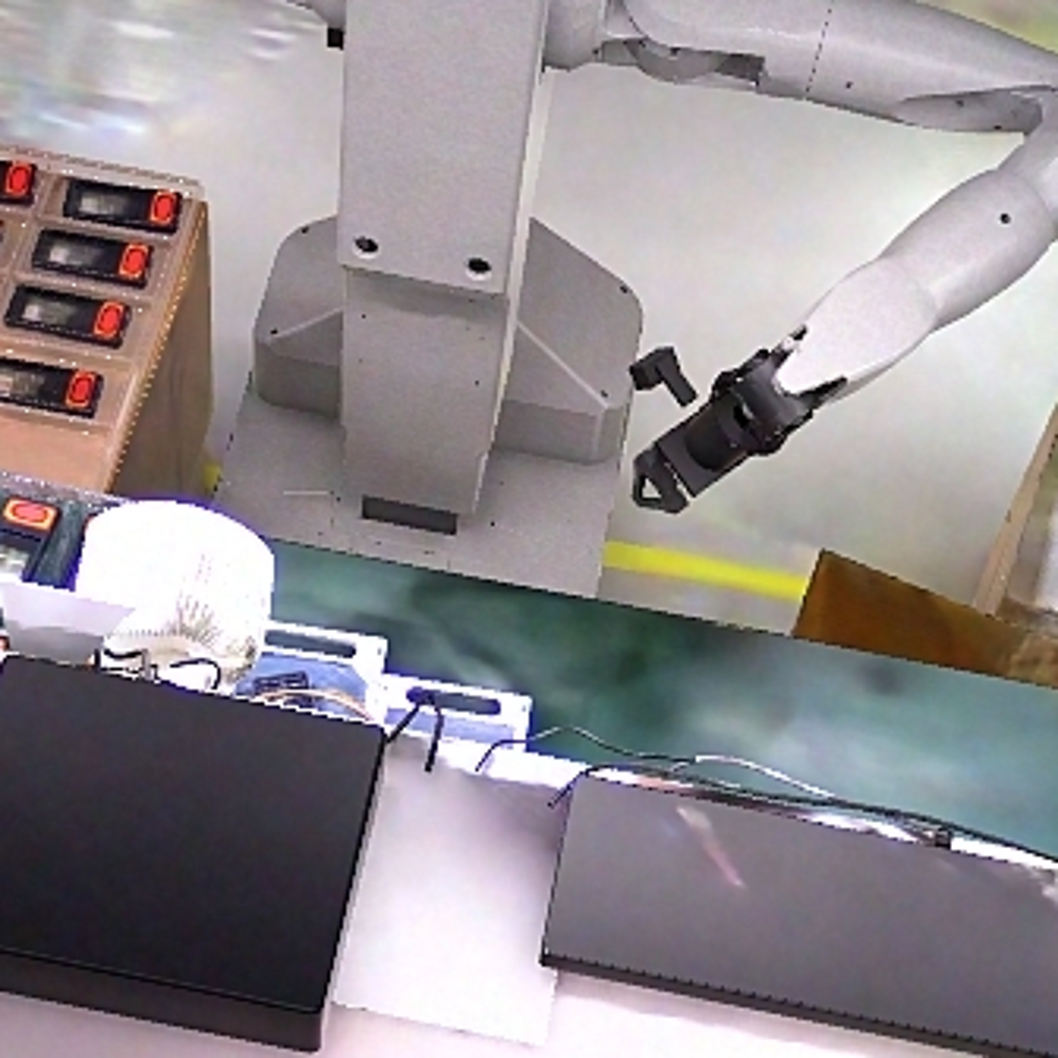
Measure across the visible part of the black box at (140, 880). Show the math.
Actual size ≈ 23.3 cm
Edge pixels: (114, 1013), (179, 687)
Size in the image = √((179 - 114)² + (1013 - 687)²) = 332 px
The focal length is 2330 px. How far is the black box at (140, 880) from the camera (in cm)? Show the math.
Distance from the camera = focal length × actual size / size in the image = 2330 × 23.3 / 332 = 163.5 cm
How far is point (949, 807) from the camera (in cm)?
217.9
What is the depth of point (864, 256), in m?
3.60
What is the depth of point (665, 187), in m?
3.65
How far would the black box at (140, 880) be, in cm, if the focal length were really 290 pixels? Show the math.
Distance from the camera = focal length × actual size / size in the image = 290 × 23.3 / 332 = 20.4 cm
